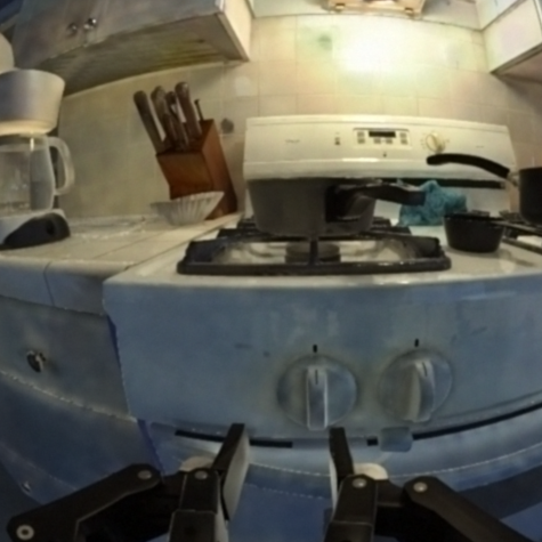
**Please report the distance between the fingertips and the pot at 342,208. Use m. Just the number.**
0.205

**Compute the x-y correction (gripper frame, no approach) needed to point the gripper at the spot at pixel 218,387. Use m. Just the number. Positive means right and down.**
-0.060, 0.015

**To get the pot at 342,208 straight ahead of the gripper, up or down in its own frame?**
up

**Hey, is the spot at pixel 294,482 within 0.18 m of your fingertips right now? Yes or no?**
Yes

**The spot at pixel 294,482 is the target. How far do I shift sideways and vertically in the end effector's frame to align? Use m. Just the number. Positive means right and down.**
-0.003, 0.097

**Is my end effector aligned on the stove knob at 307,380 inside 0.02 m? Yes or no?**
Yes

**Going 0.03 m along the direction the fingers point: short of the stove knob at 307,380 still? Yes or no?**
Yes

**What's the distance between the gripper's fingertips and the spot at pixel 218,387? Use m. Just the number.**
0.108

